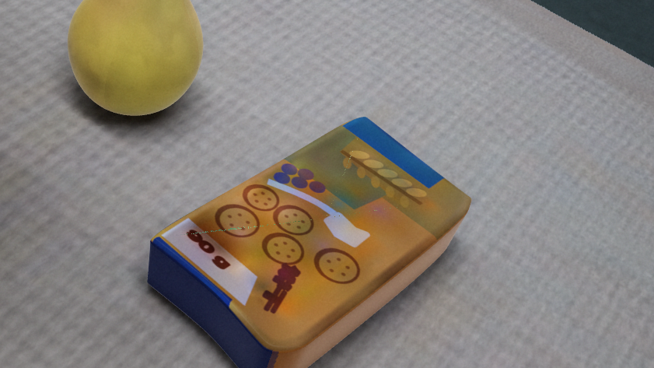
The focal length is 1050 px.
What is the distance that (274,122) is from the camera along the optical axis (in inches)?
23.83

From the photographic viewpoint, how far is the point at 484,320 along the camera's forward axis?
1.773 ft

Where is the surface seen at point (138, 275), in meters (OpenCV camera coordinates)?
(-0.090, 0.044, 0.500)

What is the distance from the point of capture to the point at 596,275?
0.587m

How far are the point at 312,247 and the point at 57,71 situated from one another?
194 millimetres

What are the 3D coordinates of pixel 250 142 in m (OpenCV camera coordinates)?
(-0.042, -0.023, 0.588)

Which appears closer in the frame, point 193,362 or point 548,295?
point 193,362

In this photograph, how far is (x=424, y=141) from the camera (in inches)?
24.79

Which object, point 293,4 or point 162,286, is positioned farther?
point 293,4

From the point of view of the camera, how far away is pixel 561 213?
0.617 meters

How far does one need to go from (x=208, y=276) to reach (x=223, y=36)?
22.7cm

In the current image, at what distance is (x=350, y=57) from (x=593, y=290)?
21.1cm

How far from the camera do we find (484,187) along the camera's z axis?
0.615 meters

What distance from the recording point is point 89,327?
0.472 metres

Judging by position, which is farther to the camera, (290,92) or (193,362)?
(290,92)

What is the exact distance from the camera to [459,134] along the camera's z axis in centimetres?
64.4

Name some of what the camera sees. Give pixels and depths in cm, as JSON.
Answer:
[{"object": "yellow pear", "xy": [159, 40], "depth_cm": 53.6}]

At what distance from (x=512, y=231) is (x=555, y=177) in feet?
0.210
